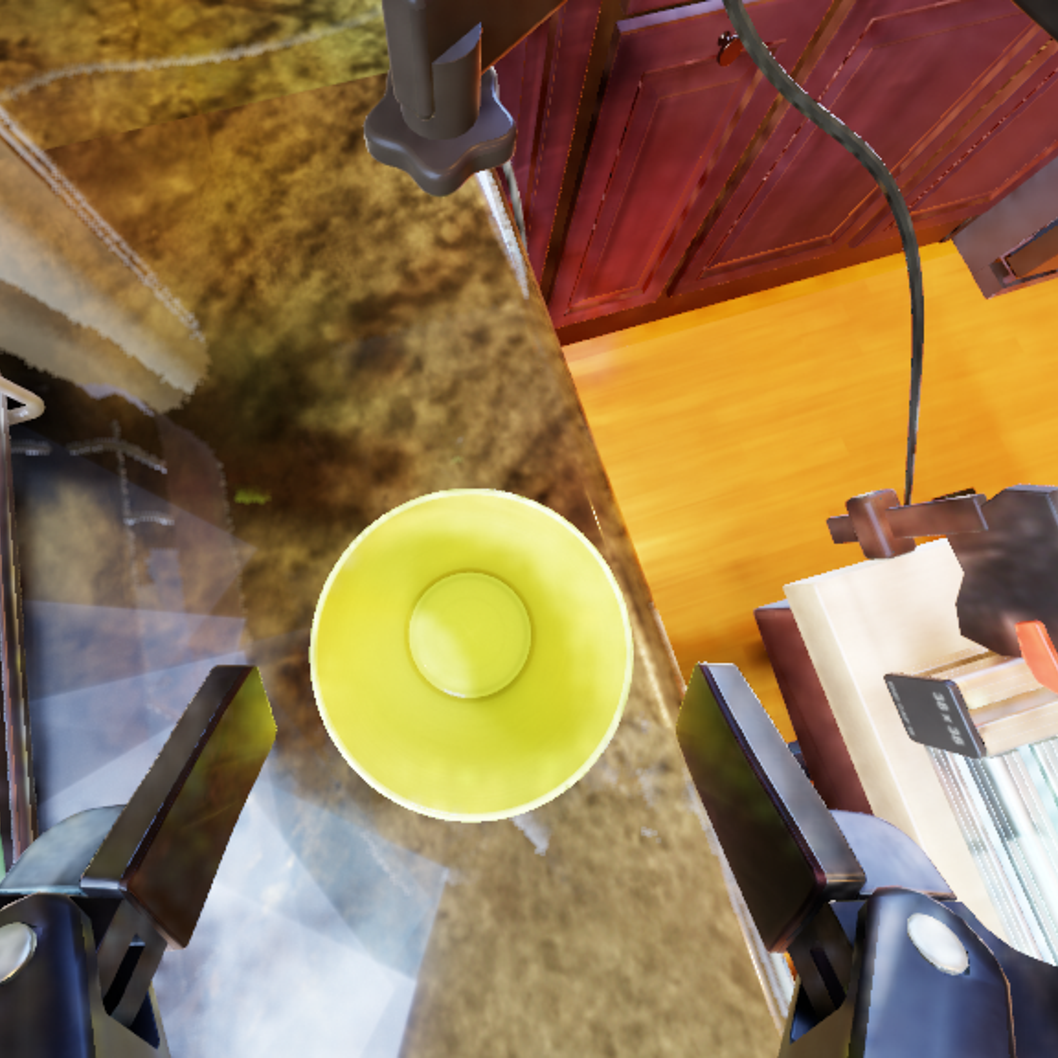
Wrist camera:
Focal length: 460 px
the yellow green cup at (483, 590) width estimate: 78 millimeters
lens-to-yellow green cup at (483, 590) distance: 195 millimeters
